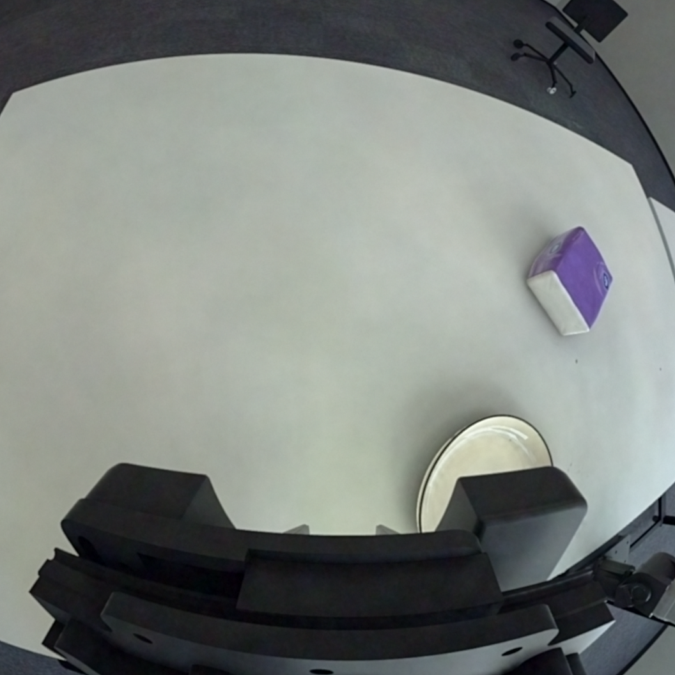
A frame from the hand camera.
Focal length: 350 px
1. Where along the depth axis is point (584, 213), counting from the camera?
48.3 centimetres
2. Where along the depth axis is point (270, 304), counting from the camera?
32.1 centimetres
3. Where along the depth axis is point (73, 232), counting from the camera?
28.4 centimetres
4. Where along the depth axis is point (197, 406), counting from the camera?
28.8 centimetres
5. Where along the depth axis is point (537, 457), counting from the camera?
33.8 centimetres
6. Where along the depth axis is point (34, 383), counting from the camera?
24.8 centimetres
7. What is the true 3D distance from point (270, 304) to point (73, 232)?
23.8 centimetres
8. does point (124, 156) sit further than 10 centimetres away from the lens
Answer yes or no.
Yes
